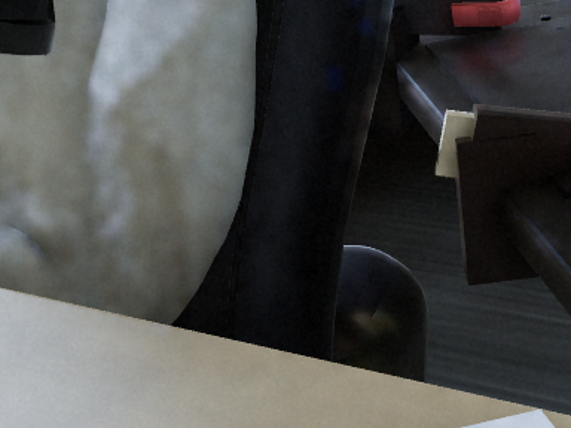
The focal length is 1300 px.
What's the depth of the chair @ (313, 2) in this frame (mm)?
477
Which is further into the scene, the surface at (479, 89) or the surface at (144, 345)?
surface at (479, 89)
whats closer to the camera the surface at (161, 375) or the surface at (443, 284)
surface at (161, 375)
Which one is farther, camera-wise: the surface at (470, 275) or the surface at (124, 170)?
surface at (470, 275)
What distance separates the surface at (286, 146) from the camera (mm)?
492
